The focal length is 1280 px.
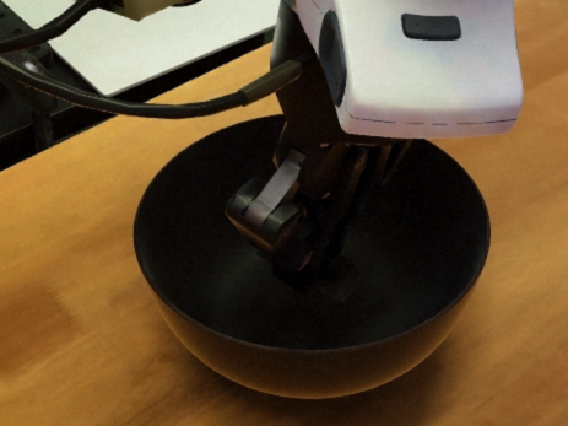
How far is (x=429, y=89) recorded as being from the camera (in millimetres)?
434

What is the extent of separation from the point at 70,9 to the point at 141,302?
0.22 meters

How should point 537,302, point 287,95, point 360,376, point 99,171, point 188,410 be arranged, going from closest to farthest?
point 287,95
point 360,376
point 188,410
point 537,302
point 99,171

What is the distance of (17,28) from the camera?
89.3cm

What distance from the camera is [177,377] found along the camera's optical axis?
0.63m

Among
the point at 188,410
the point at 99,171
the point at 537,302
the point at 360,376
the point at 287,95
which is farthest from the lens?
the point at 99,171

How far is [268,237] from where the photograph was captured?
0.53m

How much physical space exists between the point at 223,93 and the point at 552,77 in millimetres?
207

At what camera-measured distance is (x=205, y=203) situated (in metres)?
0.67

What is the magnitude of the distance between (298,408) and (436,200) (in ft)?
0.43

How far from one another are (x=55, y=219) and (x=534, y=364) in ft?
0.90

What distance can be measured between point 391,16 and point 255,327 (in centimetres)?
24.5

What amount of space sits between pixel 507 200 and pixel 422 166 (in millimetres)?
81

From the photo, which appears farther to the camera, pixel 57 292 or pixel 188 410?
pixel 57 292

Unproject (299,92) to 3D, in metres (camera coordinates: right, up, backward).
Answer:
(0.006, 0.048, -0.512)

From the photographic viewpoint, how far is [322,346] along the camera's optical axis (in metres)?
0.64

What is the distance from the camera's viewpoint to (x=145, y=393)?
2.035ft

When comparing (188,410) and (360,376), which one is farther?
(188,410)

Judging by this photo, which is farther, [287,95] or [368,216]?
[368,216]

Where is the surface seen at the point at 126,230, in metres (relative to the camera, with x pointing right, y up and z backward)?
(-0.087, -0.009, -0.707)

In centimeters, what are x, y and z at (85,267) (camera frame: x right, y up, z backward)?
(-10.7, -2.9, -68.6)

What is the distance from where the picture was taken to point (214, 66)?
90.8 cm

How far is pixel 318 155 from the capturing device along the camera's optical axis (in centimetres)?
52.7
